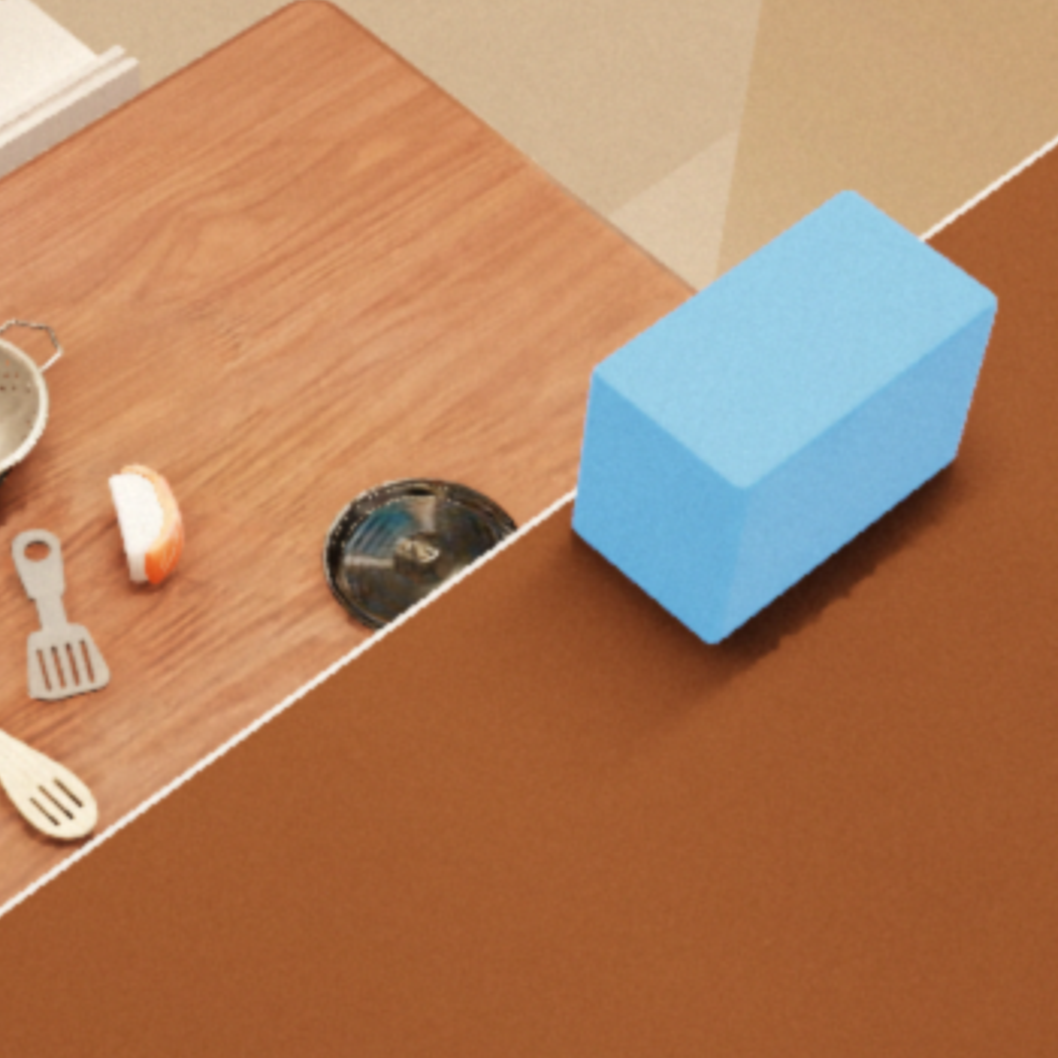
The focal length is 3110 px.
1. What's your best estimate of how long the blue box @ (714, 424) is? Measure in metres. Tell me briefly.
I'd guess 0.20m.
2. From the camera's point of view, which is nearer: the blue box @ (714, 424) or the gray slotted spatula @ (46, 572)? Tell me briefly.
It looks like the blue box is nearer.
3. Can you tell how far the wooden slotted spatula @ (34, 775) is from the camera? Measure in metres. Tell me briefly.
That's 1.42m.
